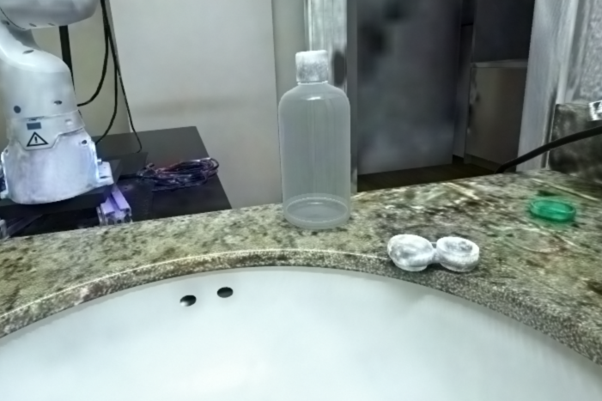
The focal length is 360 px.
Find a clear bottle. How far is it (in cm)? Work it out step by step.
Position in the image: (313, 156)
Edge pixels: (314, 80), (315, 229)
Apparent size = √((315 - 314)² + (229 - 80)²) = 149 px
True size ≈ 13.5 cm
Depth = focal length × true size / apparent size = 360 × 13.5 / 149 = 32.6 cm
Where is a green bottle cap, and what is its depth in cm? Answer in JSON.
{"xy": [544, 208], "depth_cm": 34.2}
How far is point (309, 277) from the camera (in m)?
0.31
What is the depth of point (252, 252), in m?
0.31
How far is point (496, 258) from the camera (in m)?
0.27
